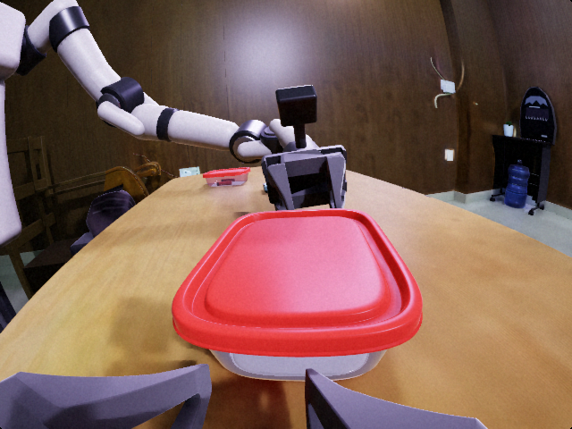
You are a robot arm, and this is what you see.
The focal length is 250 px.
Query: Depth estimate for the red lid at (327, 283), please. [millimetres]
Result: 113 millimetres
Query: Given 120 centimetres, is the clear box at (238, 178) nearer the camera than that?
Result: yes
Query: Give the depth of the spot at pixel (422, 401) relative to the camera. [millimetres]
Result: 82 millimetres
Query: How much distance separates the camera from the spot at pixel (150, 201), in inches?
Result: 21.8 inches
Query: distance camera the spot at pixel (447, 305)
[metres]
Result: 0.146 metres
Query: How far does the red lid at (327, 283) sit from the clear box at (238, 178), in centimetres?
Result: 55.1 centimetres
